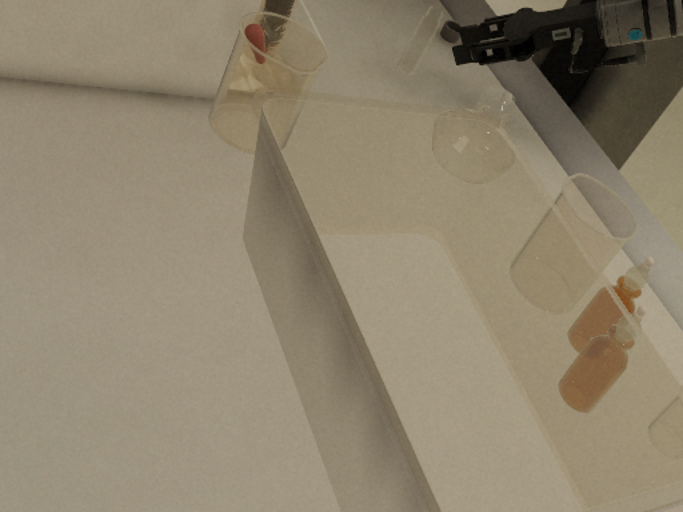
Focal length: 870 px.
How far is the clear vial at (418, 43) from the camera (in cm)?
94.2
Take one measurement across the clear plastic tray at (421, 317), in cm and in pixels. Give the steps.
Real size ≈ 23.9 cm
Edge pixels: (288, 366), (593, 256)
Size in the image = sqrt((593 - 288)^2 + (366 - 256)^2) = 324 px
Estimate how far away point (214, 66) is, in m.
0.728
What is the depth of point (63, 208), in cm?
58.8
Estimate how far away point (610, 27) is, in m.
0.856
